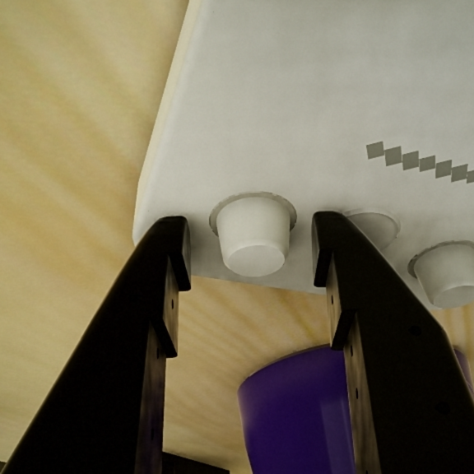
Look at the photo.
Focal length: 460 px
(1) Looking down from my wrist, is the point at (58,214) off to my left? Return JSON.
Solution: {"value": true}
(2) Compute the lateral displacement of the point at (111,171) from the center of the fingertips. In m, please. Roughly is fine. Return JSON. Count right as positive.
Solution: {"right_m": -0.03}
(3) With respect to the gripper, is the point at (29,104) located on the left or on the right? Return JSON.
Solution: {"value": "left"}
